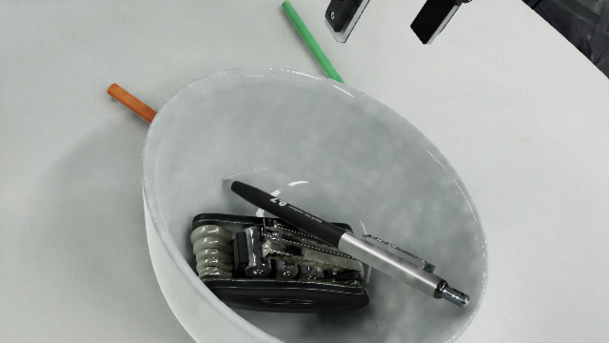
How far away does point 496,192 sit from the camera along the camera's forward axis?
1.329 feet

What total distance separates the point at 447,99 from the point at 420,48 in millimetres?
73

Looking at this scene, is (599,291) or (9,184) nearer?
(9,184)

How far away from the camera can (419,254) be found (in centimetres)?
26.7

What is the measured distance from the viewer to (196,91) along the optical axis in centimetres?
23.1

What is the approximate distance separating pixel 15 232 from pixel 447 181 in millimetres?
208

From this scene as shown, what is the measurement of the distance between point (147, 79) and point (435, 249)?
21.1cm

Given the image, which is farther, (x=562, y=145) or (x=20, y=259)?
(x=562, y=145)

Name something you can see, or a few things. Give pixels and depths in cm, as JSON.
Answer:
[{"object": "orange stick", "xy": [141, 109], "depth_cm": 31.1}, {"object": "green stick", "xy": [324, 62], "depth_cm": 41.9}]

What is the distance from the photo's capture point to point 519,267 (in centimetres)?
36.0

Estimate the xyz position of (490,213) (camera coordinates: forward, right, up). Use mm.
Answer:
(386, 138, -31)

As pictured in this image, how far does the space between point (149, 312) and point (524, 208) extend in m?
0.296

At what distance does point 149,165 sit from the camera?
0.192m

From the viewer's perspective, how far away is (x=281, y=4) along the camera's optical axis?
465 millimetres

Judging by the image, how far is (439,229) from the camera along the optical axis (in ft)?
0.855

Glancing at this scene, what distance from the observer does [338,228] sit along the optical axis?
0.237 metres

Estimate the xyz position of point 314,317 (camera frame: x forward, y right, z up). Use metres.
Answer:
(0.265, 0.005, -0.074)

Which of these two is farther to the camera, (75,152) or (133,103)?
(133,103)
